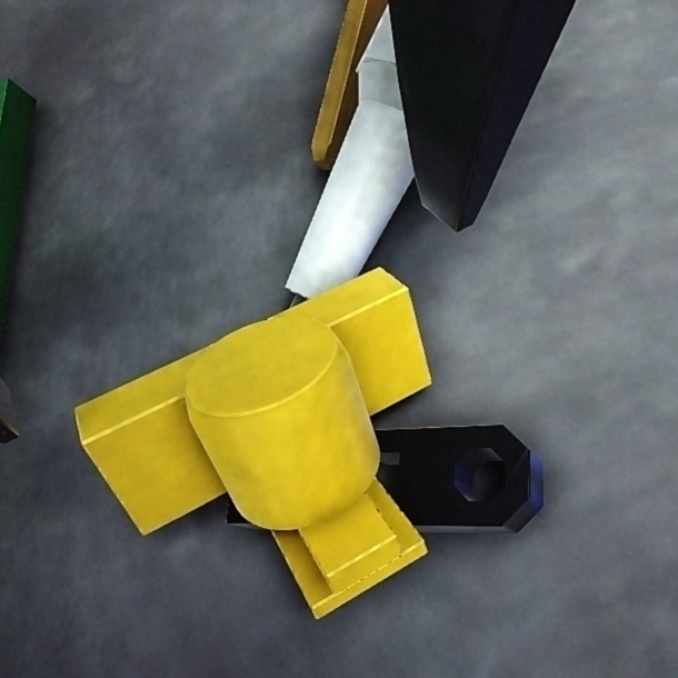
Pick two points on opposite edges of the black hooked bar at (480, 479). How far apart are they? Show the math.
True size ≈ 2.2 cm
Endpoints: (399, 479), (543, 479)
Size in the image = 543 - 399 = 144 px
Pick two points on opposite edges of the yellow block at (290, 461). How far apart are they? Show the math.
True size ≈ 4.1 cm
Endpoints: (229, 334), (355, 596)
Size in the image = √((355 - 229)² + (596 - 334)²) = 291 px
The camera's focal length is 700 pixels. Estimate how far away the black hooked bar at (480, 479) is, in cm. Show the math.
Distance from the camera = focal length · true size / size in the image = 700 · 2.2 / 144 = 10.7 cm
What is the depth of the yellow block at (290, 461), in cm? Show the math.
Distance from the camera = focal length · true size / size in the image = 700 · 4.1 / 291 = 9.9 cm
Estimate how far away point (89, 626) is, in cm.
13.5
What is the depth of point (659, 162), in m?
0.122
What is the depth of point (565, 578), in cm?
10.6
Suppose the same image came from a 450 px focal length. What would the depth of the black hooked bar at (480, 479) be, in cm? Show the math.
Distance from the camera = focal length · true size / size in the image = 450 · 2.2 / 144 = 6.9 cm
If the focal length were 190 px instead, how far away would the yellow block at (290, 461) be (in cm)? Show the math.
Distance from the camera = focal length · true size / size in the image = 190 · 4.1 / 291 = 2.7 cm
